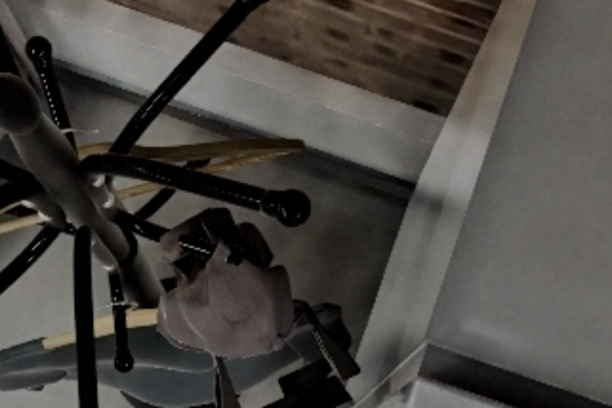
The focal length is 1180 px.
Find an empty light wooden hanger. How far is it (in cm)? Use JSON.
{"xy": [275, 149], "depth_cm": 120.1}
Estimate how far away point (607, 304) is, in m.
0.849
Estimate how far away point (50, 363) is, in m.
1.529
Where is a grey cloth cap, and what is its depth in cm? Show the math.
Location: (210, 321)
Endpoints: (230, 210), (230, 356)
Size in the image = 356 − 210 = 146 px
Real size ≈ 13.6 cm
Distance from the camera = focal length × real size ÷ size in the image = 1180 × 13.6 ÷ 146 = 109.9 cm
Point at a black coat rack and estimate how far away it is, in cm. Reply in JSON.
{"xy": [40, 145], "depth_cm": 68.8}
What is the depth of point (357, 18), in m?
1.781
